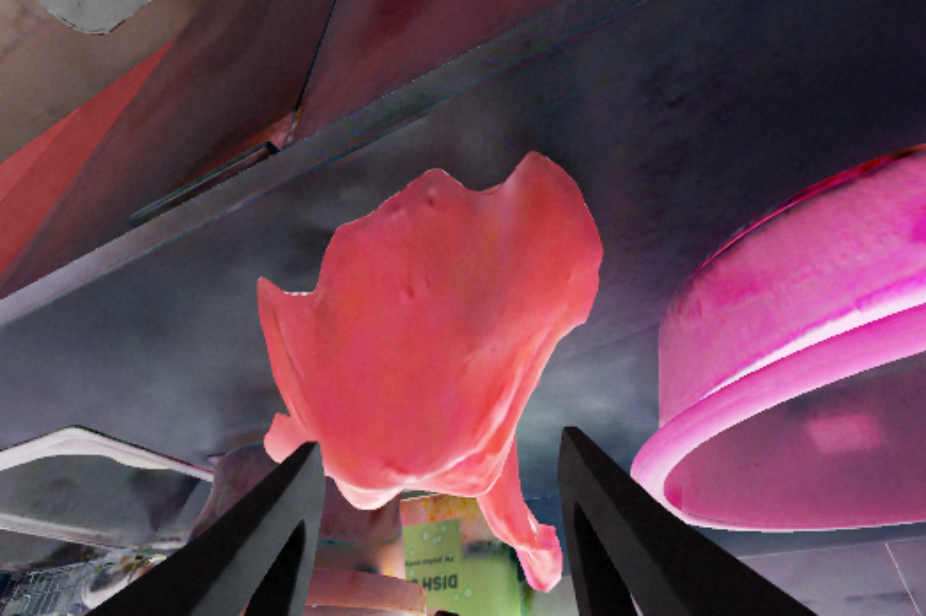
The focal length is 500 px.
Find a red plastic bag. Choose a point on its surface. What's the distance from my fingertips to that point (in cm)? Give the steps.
Where the fingertips would meet: at (442, 456), depth ≈ 10.9 cm
Red plastic bag: at (378, 388), depth ≈ 17.3 cm
Forward = object depth − fingertip depth = 17.3 − 10.9 = 6.4 cm
Right of the fingertips ≈ -2.6 cm
Down from the fingertips ≈ -0.1 cm
Distance = √(forward² + right² + down²) = √(6.4² + (-2.6)² + (-0.1)²) = 6.9 cm
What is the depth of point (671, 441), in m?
0.240
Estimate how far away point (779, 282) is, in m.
0.232
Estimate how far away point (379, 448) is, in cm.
17.3
